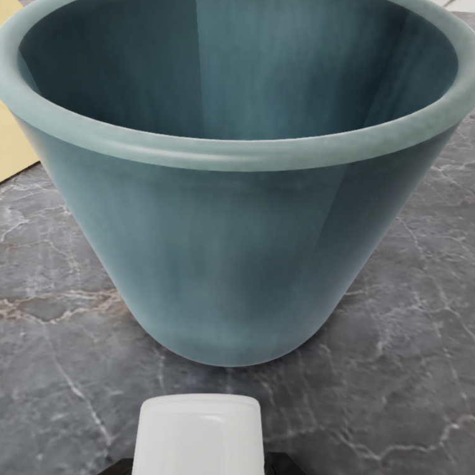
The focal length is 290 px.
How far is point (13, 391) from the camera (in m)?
0.08
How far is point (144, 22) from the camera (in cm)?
6.9
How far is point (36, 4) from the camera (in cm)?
5.0
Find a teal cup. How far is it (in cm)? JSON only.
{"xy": [246, 233], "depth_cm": 3.4}
